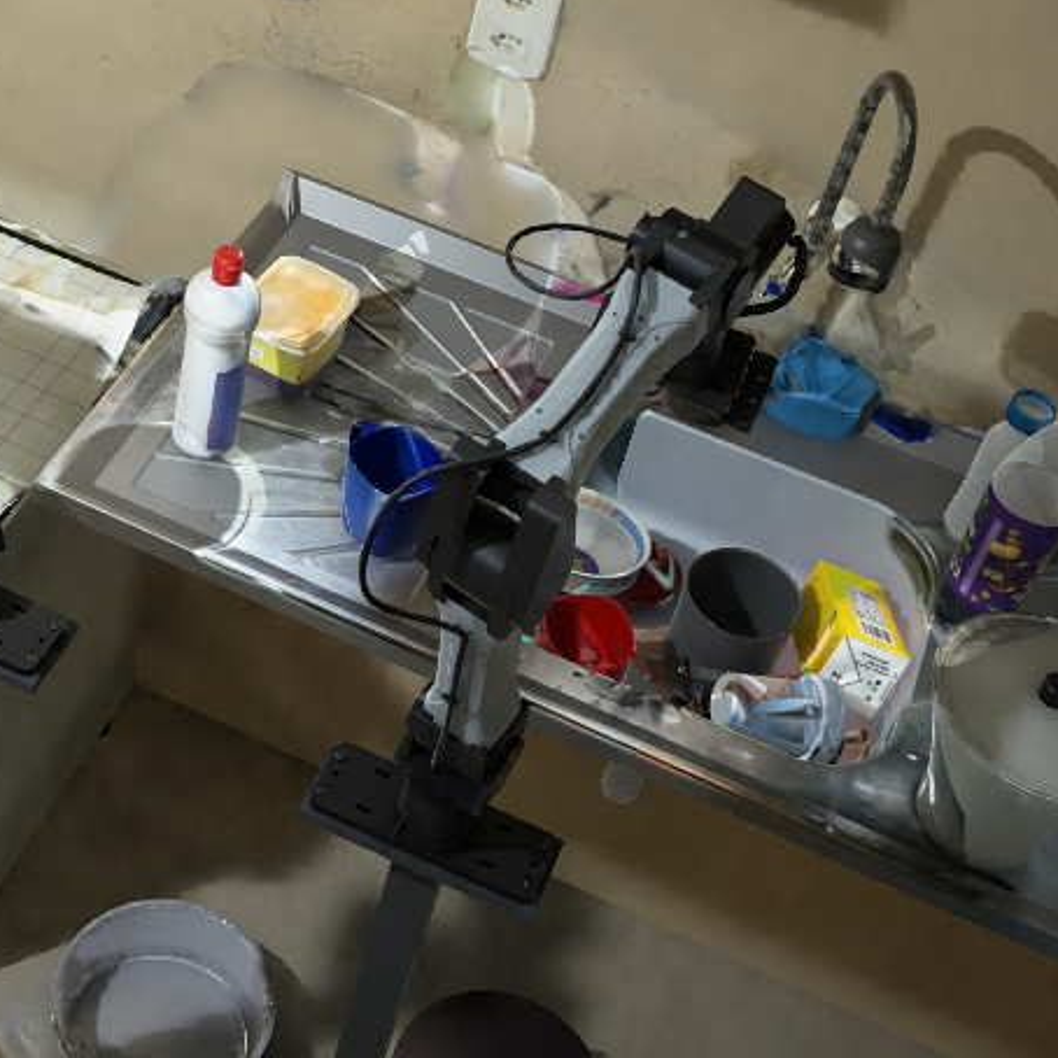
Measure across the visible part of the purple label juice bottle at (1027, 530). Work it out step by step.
Physical size ≈ 7.7 cm
Opposite edges: (978, 505), (1057, 545)
Size in pixels = sqrt((1057 - 978)^2 + (545 - 505)^2) = 89 px
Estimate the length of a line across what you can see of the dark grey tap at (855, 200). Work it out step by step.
Physical size ≈ 18.9 cm
Opposite edges: (845, 288), (871, 79)
Size in pixels = sqrt((871 - 845)^2 + (288 - 79)^2) = 211 px
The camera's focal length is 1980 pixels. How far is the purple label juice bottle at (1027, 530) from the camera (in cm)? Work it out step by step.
Depth = focal length * physical size / size in pixels = 1980 * 7.7 / 89 = 171.3 cm
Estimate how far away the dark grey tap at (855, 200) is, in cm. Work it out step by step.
Depth = focal length * physical size / size in pixels = 1980 * 18.9 / 211 = 177.4 cm
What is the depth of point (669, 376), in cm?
152.3
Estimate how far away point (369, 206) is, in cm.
218.8
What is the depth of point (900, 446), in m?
2.074
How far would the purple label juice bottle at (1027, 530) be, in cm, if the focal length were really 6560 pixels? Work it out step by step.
Depth = focal length * physical size / size in pixels = 6560 * 7.7 / 89 = 567.6 cm
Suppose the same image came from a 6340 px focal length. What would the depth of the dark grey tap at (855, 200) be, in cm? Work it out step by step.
Depth = focal length * physical size / size in pixels = 6340 * 18.9 / 211 = 567.9 cm
